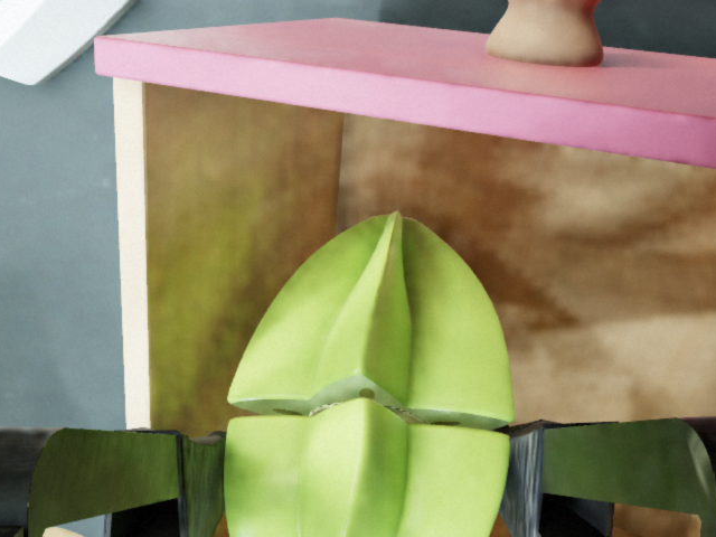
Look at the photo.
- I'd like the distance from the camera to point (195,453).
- ~12.2 centimetres.
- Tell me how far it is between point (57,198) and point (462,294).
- ~16.5 centimetres.
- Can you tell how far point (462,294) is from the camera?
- ~14.8 centimetres.
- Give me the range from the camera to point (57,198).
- ~25.7 centimetres.
